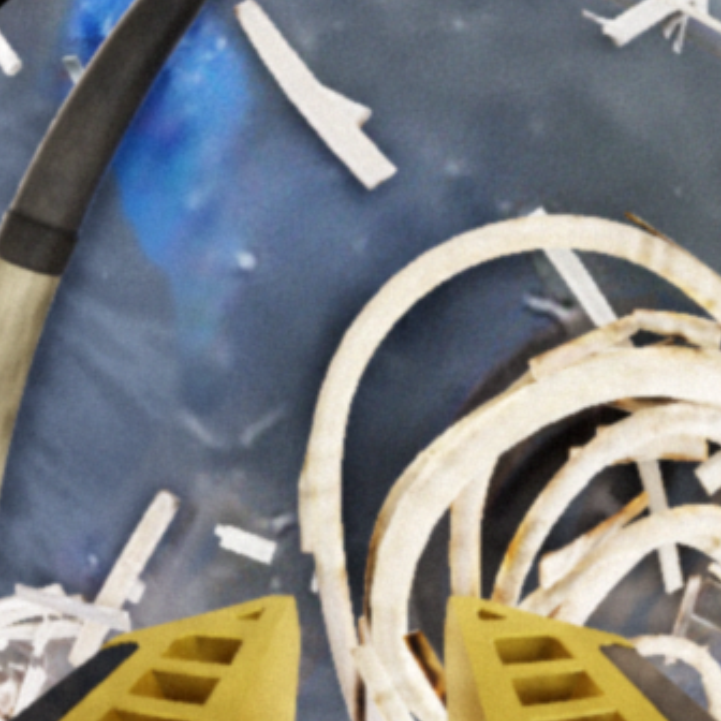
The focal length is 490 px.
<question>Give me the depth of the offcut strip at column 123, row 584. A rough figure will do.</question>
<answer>The depth of the offcut strip at column 123, row 584 is 15 cm.</answer>
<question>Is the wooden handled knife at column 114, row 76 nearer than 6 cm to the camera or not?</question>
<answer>No</answer>
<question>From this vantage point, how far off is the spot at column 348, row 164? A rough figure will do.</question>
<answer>The picture puts the spot at column 348, row 164 at a depth of 13 cm.</answer>
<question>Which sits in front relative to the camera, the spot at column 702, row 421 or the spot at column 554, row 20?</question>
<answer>The spot at column 702, row 421 and the spot at column 554, row 20 differ in depth, and the closer of them is the spot at column 702, row 421.</answer>
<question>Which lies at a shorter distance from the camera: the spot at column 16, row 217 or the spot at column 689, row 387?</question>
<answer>Of the spot at column 689, row 387 and the spot at column 16, row 217, the one nearer the lens is the spot at column 689, row 387.</answer>
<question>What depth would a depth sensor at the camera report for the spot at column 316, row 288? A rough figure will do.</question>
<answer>The depth of the spot at column 316, row 288 is 14 cm.</answer>
